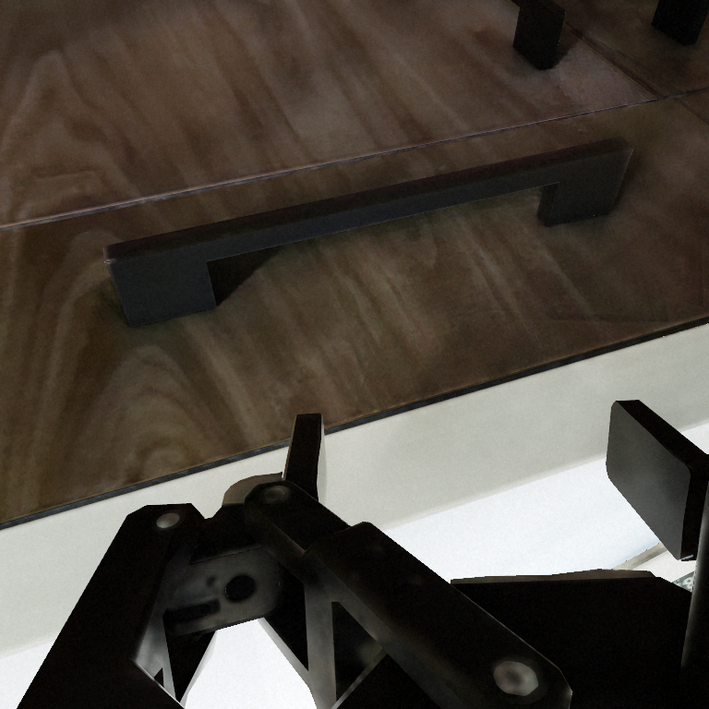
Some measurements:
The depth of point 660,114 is 35 centimeters.
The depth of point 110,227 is 29 centimeters.
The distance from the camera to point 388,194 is 25 centimeters.
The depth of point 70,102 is 36 centimeters.
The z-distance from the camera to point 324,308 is 25 centimeters.
